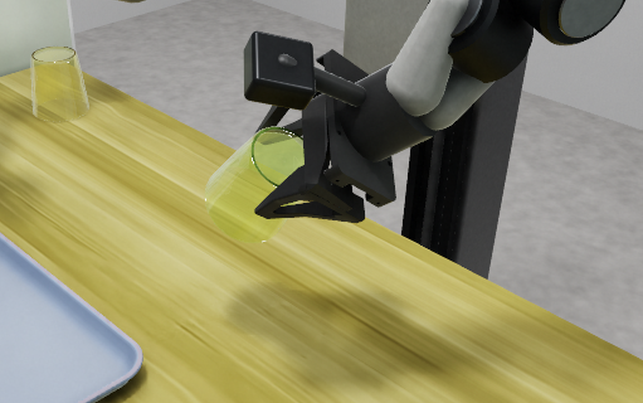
depth to the spot at (x=154, y=251) (mm)	832
Euclidean distance the spot at (x=154, y=251) to the pale yellow glass cup seen at (x=63, y=85) (mm)	332
distant one of the spot at (x=488, y=106), the spot at (x=603, y=234)	spot at (x=603, y=234)
the pale yellow glass cup seen at (x=63, y=85) depth (from camera) (mm)	1049
the spot at (x=253, y=82) observed depth (mm)	515
3D dist the spot at (x=510, y=271) to the spot at (x=327, y=198) (mm)	1605
sensor-to-spot at (x=96, y=275) distance (mm)	794
